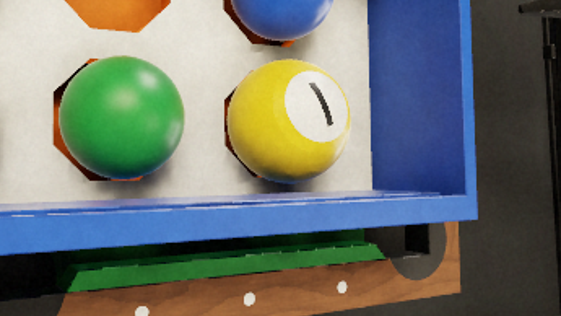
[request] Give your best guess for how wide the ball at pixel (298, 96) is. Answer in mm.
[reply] About 32 mm
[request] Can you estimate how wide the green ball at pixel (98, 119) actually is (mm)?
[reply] About 29 mm
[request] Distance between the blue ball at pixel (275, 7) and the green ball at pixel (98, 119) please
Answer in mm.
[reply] About 56 mm
